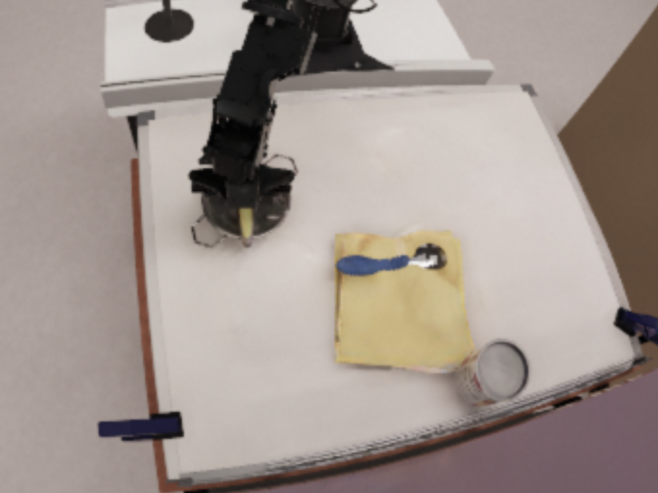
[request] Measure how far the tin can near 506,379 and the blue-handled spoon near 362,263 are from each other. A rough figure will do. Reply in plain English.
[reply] About 20 centimeters, straight-line.
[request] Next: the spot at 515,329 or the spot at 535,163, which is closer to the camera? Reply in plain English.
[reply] The spot at 515,329 is in front.
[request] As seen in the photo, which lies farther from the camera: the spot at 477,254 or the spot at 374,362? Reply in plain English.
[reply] The spot at 477,254, it's more distant.
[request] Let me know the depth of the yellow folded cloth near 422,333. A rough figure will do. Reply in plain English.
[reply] That's 54 centimeters.
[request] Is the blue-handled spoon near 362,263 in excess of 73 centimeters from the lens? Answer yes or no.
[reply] no
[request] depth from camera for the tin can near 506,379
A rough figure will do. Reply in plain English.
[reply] 50 centimeters, roughly.
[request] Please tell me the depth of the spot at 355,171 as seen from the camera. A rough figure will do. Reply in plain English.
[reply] 62 centimeters from the camera.
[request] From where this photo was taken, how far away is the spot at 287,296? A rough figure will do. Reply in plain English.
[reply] Depth: 55 centimeters.
